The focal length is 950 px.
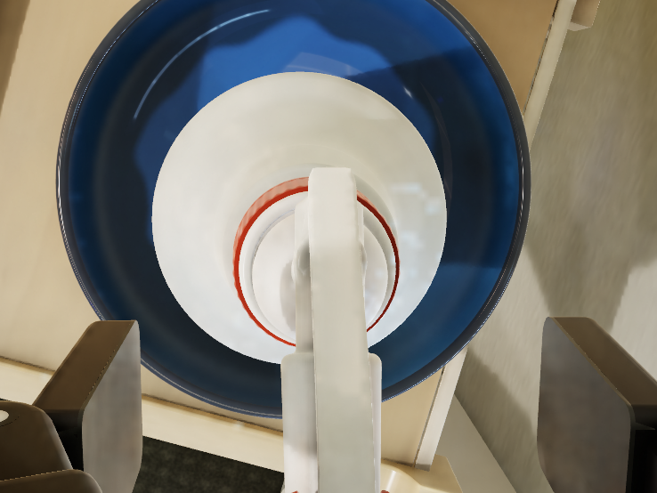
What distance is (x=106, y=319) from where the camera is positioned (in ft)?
1.22

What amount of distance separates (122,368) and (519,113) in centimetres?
27.8

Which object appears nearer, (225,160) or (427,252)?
(225,160)

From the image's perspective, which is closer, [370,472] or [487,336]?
[370,472]

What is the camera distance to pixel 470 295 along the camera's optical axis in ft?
1.29

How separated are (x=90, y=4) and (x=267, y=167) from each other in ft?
0.82

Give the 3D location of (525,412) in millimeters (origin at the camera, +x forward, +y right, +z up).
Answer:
(717, 148, -124)

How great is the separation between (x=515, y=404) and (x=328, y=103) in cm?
53.2

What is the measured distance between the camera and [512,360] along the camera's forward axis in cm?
78.1

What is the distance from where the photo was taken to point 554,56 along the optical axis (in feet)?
1.43

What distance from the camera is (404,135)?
265mm

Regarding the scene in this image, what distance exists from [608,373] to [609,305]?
1.752ft

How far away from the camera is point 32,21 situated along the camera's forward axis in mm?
422

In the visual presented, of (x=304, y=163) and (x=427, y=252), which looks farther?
(x=427, y=252)

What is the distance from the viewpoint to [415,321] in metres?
0.41

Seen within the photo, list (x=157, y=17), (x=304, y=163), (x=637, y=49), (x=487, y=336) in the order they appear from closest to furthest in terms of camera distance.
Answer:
1. (x=304, y=163)
2. (x=157, y=17)
3. (x=637, y=49)
4. (x=487, y=336)

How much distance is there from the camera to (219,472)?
1187 mm

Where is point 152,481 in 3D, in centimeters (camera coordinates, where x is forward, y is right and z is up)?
(118.4, -22.0, -29.5)

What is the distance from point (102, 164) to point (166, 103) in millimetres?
39

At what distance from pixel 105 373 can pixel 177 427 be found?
1.148ft

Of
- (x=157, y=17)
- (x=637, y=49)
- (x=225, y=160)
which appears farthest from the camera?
(x=637, y=49)

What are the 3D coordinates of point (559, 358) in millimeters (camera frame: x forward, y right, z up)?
(125, 30, -15)

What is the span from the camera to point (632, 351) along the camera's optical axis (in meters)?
0.57
